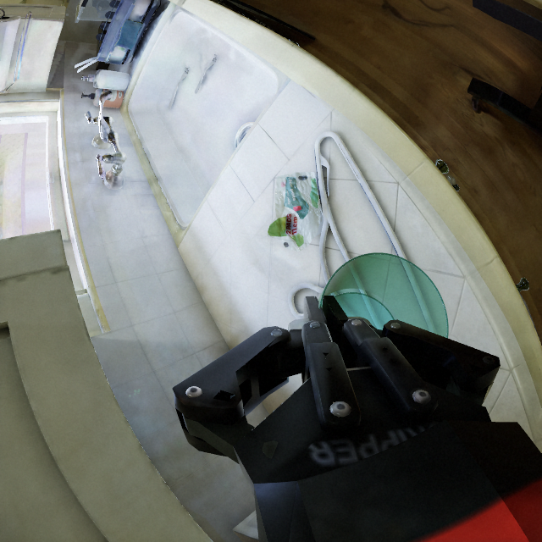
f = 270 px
### What is the longest measurement of the crumpled plastic bag? Roughly is fine.
0.13 meters

### How far is the tap spout seen at <105, 132> to the crumpled plastic bag seen at <292, 221>? Roughly is fine.
0.62 meters

### Find the true width of the crumpled plastic bag. Roughly is fine.
0.08 meters

